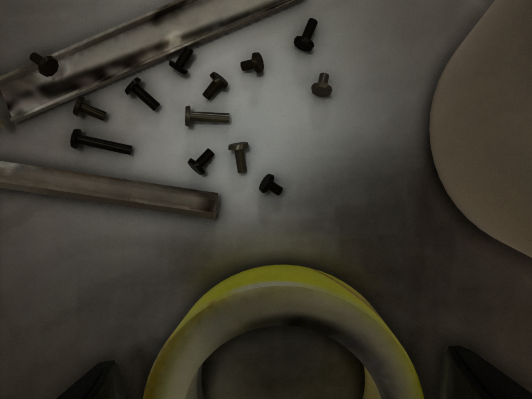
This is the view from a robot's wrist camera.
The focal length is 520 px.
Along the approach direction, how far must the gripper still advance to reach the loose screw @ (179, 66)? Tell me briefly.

Still 36 millimeters.

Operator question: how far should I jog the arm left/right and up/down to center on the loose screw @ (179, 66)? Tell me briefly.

The offset is 19 millimeters left and 51 millimeters up.

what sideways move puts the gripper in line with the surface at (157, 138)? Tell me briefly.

Just about 25 millimeters left.

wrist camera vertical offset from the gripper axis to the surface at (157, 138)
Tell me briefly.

Target offset 36 millimeters up.

